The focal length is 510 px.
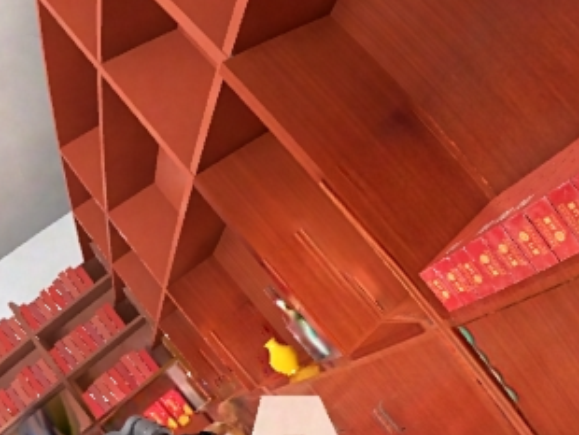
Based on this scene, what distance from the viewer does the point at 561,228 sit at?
615 mm

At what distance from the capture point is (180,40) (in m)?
1.623

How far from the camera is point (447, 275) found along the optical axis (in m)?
0.843

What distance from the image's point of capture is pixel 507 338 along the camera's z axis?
0.806 meters

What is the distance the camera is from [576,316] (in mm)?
665

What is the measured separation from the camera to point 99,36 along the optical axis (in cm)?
139.1

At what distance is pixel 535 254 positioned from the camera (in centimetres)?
67.1
